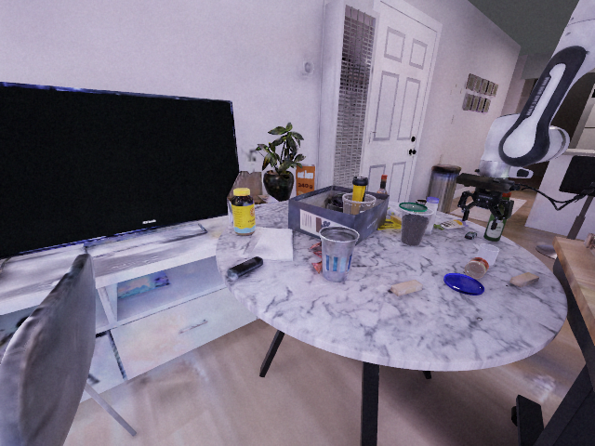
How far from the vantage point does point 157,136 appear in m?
1.065

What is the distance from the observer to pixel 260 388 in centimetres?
110.6

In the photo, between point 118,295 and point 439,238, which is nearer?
point 439,238

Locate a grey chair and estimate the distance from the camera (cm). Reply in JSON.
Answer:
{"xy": [49, 399], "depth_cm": 46.6}

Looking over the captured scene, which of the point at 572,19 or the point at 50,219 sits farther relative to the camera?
the point at 50,219

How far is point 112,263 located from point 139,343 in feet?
1.171

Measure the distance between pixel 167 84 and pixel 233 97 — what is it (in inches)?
13.91

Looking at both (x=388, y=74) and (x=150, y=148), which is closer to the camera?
(x=150, y=148)

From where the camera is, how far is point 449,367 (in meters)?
0.415

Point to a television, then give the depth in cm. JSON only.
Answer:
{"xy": [111, 154], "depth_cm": 98.4}

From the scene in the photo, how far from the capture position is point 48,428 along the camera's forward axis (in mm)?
471

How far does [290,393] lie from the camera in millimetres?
1089

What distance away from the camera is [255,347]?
51.54 inches

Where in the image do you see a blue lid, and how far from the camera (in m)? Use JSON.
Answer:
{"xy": [464, 282], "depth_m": 0.620}

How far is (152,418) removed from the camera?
98.6cm

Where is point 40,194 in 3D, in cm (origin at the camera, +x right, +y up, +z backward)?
(-94.1, 10.4, -88.9)

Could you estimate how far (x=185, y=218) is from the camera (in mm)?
1211

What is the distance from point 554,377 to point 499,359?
4.234 feet

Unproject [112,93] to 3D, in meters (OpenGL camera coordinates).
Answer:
(-0.722, 0.505, -0.946)

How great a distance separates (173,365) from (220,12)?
1822 millimetres
